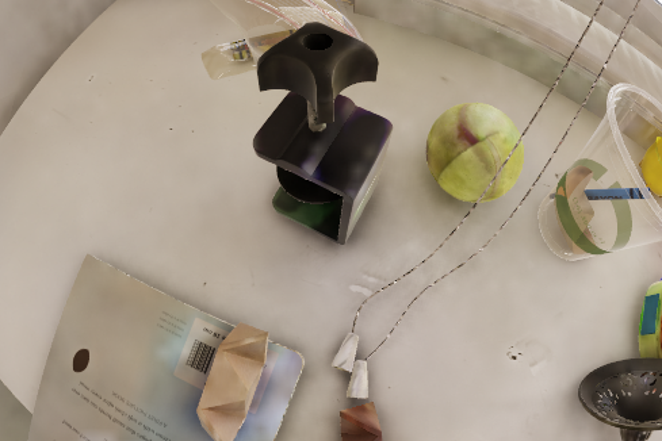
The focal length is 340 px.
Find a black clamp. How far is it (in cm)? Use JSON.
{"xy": [310, 156], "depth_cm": 14.1}
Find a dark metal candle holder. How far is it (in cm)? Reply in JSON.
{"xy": [639, 420], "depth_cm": 13.6}
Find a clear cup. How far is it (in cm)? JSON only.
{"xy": [641, 145], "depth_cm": 14.4}
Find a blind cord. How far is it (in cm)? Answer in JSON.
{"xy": [354, 388], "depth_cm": 17.1}
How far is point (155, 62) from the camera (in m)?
0.26
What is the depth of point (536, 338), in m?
0.19
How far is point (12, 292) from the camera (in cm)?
19.5
